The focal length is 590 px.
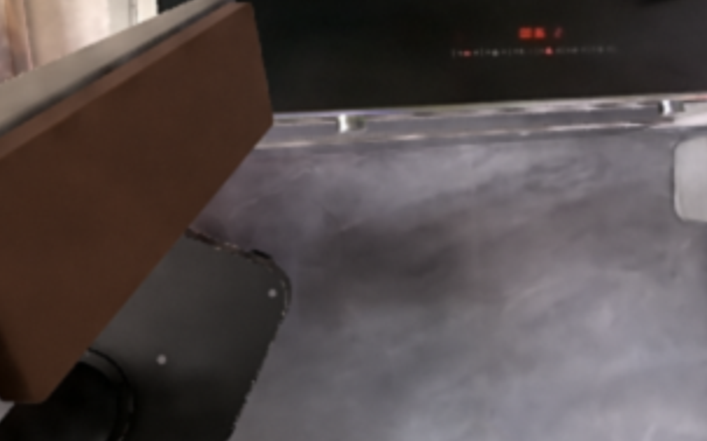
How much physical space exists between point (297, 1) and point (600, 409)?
1.278 m

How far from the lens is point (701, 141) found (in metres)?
1.301

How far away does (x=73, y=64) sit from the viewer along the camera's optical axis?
6.7 centimetres

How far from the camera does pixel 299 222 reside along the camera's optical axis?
1461 millimetres

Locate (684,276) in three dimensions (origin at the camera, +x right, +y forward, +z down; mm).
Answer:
(885, 1449, 158)

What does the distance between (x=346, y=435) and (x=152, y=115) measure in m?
1.487

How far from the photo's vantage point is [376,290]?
1.463 meters

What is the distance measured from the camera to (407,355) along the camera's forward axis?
4.808ft

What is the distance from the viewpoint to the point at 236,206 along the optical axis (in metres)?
1.462

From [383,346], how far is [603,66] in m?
0.959

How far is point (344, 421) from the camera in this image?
1.471 meters

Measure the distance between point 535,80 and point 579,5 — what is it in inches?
4.57

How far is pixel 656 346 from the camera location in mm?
1455

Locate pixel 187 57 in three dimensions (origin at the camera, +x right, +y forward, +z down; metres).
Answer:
(-0.019, 0.074, -0.020)

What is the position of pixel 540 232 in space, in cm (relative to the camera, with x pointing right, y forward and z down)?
(48.1, 145.2, 3.1)

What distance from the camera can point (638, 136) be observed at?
1.441m
